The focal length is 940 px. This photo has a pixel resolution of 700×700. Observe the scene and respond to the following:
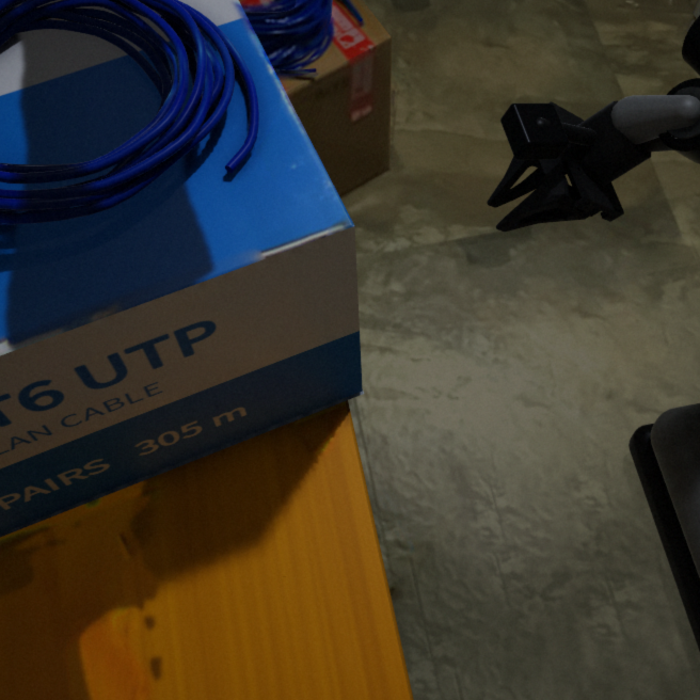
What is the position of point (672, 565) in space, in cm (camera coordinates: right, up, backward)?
(46.1, -30.7, -135.0)

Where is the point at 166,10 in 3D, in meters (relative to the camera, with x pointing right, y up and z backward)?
(-0.121, 0.224, -0.620)

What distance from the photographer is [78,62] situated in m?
0.616

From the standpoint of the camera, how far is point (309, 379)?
0.712m

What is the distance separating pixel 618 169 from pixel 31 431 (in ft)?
1.672

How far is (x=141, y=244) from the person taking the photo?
1.813 ft

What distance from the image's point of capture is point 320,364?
697 mm

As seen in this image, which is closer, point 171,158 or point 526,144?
point 171,158

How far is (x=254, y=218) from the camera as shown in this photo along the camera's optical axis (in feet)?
1.832

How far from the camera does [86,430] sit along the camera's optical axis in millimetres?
640

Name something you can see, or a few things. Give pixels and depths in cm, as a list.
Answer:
- blue cable coil (123, 180): 53.4 cm

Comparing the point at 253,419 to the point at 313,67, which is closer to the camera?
the point at 253,419

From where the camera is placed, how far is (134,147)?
542 millimetres

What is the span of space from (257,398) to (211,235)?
183mm

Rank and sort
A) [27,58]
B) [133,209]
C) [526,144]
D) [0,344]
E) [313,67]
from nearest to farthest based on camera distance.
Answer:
[0,344]
[133,209]
[27,58]
[526,144]
[313,67]

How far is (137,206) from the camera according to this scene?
565 millimetres

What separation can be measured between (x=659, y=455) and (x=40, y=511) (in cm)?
91.5
